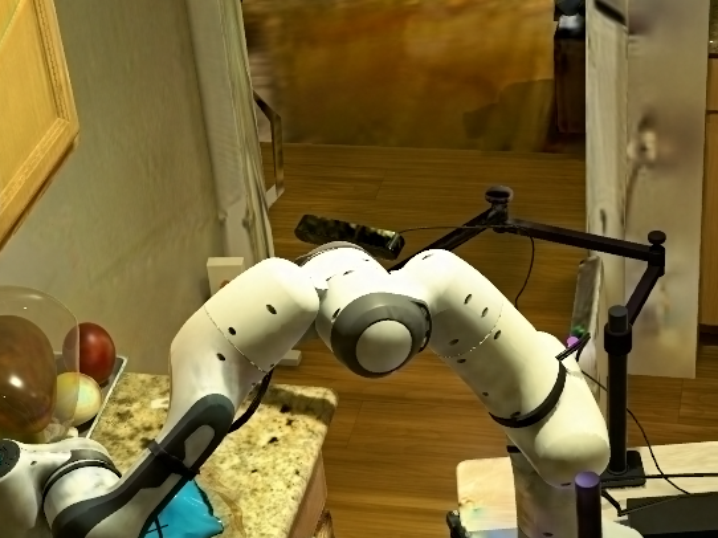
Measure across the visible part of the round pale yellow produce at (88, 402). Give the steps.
Real size: about 7.1 cm
Opposite edges: (85, 422), (92, 379)
Apparent size = sqrt((92 - 85)^2 + (422 - 379)^2) = 44 px
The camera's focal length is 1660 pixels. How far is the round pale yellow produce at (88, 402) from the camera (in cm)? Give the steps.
Depth = focal length * real size / apparent size = 1660 * 7.1 / 44 = 267.9 cm
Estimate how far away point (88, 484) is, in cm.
190.0
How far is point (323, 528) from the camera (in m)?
2.807
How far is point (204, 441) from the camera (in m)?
1.894
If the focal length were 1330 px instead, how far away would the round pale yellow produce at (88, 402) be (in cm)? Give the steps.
Depth = focal length * real size / apparent size = 1330 * 7.1 / 44 = 214.6 cm
